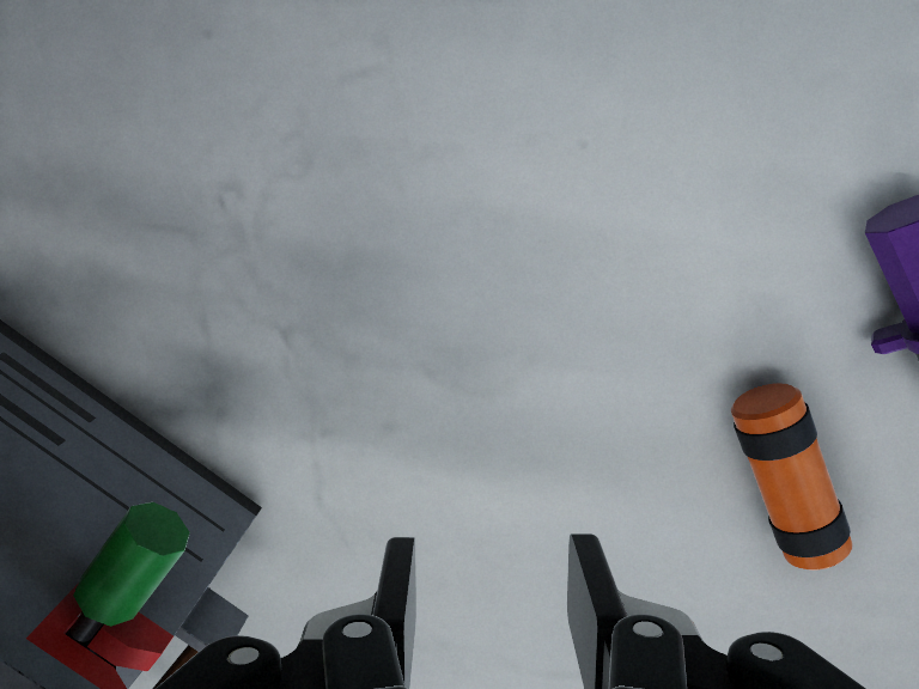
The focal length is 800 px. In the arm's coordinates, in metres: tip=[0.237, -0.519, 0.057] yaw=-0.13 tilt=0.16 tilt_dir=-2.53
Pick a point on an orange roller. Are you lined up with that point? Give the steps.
Orange roller: at (804, 494)
Going straight down, the gripper lands at: (512, 421)
Offset right in the picture ≈ 0.087 m
Offset up in the picture ≈ -0.009 m
Picture right, in the arm's axes = (cos(yaw), sin(yaw)) = (cos(-0.13), sin(-0.13)) = (0.992, -0.130)
Picture up, in the arm's axes = (-sin(yaw), cos(yaw)) = (0.130, 0.992)
Move = offset right × picture right + offset up × picture up = 0.087 × (0.992, -0.130) + (-0.009) × (0.130, 0.992) = (0.085, -0.020) m
Goal = tip + move = (0.237, -0.519) + (0.085, -0.020) = (0.322, -0.539) m
Distance to move = √(0.085² + (-0.020)²) = 0.087 m
Lined up (within 0.02 m)? 0.087 ≥ 0.02, so no
